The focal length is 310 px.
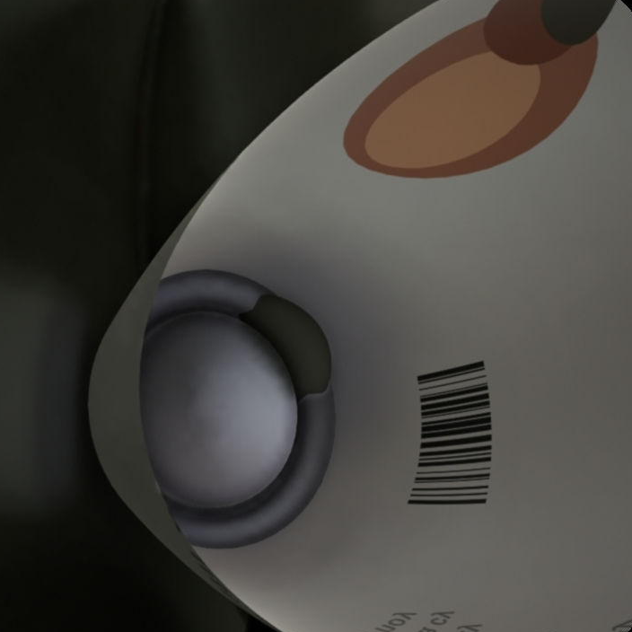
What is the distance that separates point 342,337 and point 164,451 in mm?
47

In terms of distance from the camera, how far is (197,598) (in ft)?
0.222

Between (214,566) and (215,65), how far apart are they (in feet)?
0.353

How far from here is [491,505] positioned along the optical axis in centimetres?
3.8

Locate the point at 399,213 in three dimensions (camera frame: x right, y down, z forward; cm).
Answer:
(1.4, -1.7, 4.9)

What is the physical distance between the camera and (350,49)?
0.062m

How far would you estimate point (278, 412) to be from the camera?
64mm

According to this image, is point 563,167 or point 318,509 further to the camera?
point 318,509

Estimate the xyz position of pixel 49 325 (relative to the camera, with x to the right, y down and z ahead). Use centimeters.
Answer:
(-4.3, 0.1, 3.7)

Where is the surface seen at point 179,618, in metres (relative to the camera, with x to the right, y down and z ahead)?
(-0.039, 0.088, 0.052)

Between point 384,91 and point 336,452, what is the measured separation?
0.072 m

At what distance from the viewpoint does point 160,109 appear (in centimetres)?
6.2

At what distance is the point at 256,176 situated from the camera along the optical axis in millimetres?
32

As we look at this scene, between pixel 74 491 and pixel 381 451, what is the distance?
0.062m

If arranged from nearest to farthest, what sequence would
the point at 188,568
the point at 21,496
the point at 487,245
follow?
the point at 21,496, the point at 487,245, the point at 188,568

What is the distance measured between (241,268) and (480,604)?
0.071m

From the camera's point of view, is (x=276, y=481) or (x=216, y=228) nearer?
(x=216, y=228)

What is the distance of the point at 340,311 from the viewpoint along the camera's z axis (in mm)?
71

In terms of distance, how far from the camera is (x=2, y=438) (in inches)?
0.93

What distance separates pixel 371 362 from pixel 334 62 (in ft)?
0.259

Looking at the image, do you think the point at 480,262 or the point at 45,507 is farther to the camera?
the point at 480,262

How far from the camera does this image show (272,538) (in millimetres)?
51

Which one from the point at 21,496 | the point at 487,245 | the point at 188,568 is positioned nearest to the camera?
the point at 21,496
